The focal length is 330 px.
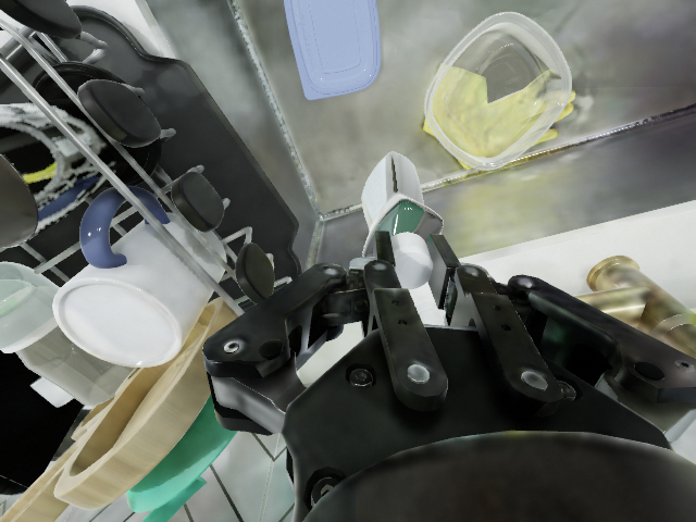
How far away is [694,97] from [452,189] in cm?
36.5

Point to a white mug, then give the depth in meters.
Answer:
(148, 325), 0.221 meters

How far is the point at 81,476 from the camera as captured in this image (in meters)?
0.179

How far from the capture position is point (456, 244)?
42.2cm

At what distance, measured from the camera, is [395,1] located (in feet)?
1.414

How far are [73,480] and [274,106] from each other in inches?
18.79

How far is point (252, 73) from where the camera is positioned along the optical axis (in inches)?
17.77

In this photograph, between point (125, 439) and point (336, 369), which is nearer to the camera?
point (336, 369)

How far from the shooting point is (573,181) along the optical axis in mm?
448

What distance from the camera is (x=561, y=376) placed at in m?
0.085

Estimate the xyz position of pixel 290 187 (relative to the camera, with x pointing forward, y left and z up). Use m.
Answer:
(0.494, 0.086, 0.111)

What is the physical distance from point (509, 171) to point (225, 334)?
0.548m

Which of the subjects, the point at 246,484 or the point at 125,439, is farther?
the point at 246,484

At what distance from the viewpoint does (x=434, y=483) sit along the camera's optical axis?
3.8cm

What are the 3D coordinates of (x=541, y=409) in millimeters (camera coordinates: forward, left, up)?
(71, -42, -32)

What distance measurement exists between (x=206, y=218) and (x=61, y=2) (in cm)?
13.3

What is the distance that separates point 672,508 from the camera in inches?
1.30

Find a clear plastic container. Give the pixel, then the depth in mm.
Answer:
[491,98], 480 mm

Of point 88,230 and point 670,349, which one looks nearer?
point 670,349
